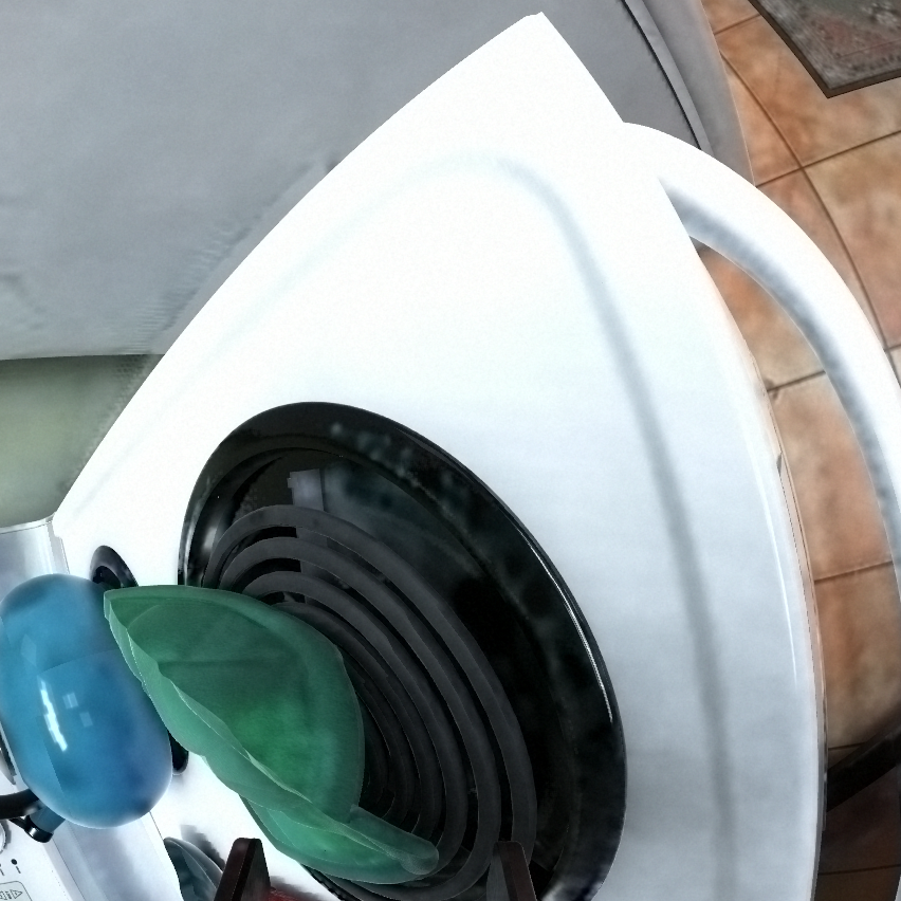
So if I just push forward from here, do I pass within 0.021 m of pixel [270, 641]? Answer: nope
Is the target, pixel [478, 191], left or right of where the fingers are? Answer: right
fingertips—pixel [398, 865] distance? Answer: 0.066 m
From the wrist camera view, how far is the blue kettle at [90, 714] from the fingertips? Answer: 0.232 m
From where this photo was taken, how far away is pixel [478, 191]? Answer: 0.119 m
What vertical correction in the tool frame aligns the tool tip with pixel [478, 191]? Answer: 0.167 m up
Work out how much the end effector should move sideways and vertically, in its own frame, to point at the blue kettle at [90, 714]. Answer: 0.175 m left and 0.059 m down
